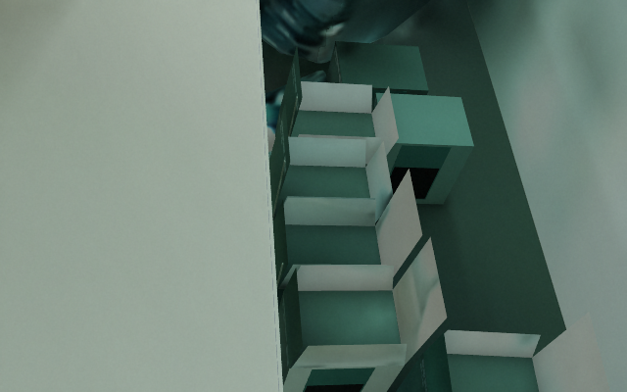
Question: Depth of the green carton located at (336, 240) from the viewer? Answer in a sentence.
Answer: It's roughly 835 mm from the lens.

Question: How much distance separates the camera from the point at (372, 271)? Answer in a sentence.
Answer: It's about 776 mm away.

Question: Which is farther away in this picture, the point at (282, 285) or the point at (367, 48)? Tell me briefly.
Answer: Farther: the point at (367, 48)

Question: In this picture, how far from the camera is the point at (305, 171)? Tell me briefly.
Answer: 885 mm from the camera.

